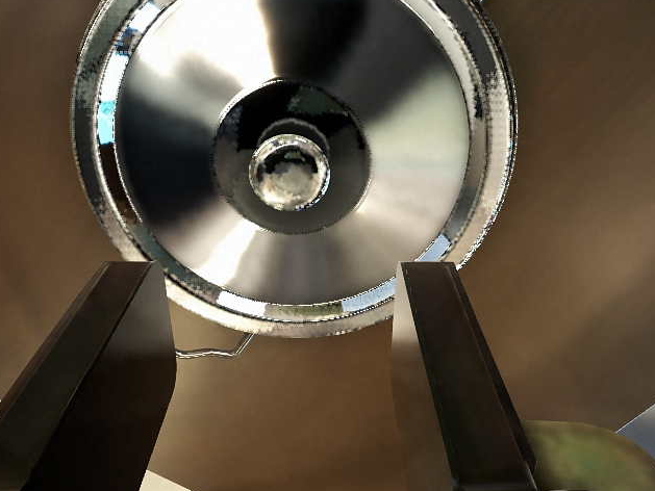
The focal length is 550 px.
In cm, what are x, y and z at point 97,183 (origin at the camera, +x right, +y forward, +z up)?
(-5.3, 12.8, 1.4)

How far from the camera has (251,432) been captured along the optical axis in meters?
0.21

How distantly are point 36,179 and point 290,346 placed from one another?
0.10 meters

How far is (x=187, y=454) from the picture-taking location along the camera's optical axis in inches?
8.45

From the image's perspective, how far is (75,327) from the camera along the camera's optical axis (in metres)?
0.06

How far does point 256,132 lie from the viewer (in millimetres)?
121

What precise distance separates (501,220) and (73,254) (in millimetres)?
133

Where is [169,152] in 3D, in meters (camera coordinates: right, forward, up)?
(-0.036, 0.126, 0.021)

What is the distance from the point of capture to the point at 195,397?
201 millimetres

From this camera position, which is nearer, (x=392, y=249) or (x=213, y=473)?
(x=392, y=249)

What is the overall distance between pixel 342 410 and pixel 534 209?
99 millimetres

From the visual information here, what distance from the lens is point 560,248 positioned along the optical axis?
0.562ft

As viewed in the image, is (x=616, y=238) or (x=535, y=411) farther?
(x=535, y=411)

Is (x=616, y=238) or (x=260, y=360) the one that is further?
(x=260, y=360)

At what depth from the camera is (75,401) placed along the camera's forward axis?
49 millimetres

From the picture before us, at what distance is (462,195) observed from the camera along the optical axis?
0.13 metres
